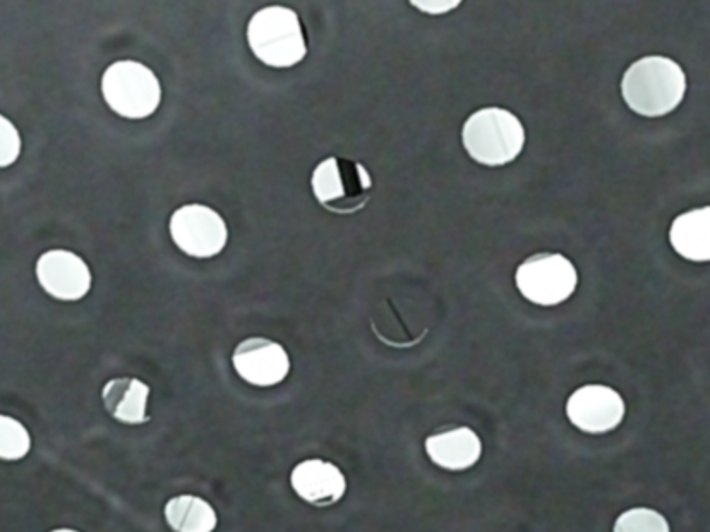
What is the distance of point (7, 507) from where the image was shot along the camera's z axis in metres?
0.164

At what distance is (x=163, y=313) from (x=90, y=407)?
15 millimetres

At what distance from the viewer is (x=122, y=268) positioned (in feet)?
0.485

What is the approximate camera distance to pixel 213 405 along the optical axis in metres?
0.153

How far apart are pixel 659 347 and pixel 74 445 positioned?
65 mm

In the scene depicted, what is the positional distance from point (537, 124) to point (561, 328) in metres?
0.022

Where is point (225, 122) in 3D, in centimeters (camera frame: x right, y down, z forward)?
(-1.3, -1.4, 13.9)

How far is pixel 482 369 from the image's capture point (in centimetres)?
14.7

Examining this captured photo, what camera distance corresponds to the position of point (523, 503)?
153 mm

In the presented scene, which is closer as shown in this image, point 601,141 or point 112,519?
point 601,141

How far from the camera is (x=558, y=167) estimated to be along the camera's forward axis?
0.136 m

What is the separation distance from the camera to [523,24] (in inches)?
5.13

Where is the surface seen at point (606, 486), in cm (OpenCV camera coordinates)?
(2.7, 2.4, 15.1)

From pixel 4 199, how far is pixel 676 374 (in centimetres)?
7.1

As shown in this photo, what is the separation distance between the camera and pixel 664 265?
0.455 feet

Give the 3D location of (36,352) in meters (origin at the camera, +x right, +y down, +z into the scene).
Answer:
(-0.034, 0.009, 0.154)

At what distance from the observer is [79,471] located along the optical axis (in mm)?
160

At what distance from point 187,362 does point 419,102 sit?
0.039 m

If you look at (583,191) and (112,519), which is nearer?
(583,191)
